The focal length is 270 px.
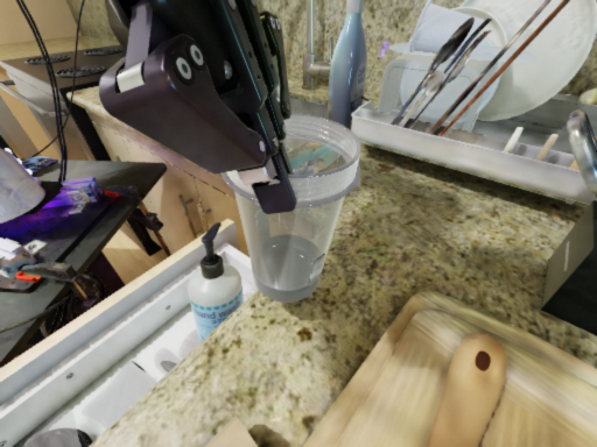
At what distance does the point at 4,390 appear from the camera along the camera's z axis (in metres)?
0.30

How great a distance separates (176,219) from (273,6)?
83.4 centimetres

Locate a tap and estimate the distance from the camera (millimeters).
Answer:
(310,64), 902 millimeters

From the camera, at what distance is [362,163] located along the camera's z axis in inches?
22.13

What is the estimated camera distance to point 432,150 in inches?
18.01

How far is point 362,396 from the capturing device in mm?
231

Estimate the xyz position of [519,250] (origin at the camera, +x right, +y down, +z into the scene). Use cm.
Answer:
(30.7, 3.8, 37.7)

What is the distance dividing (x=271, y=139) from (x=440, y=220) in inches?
14.87

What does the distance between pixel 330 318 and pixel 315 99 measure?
789 millimetres

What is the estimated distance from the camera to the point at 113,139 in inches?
38.84

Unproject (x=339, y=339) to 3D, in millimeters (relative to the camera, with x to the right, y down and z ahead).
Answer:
(43, 121, 285)

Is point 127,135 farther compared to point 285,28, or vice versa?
point 285,28

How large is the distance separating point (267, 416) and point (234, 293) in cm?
14.1

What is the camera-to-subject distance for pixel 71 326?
0.34 metres

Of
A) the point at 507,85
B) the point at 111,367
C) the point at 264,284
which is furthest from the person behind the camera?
the point at 507,85

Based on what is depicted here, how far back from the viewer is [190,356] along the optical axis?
273 mm

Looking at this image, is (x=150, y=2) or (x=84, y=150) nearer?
(x=150, y=2)

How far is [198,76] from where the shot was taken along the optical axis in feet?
0.28
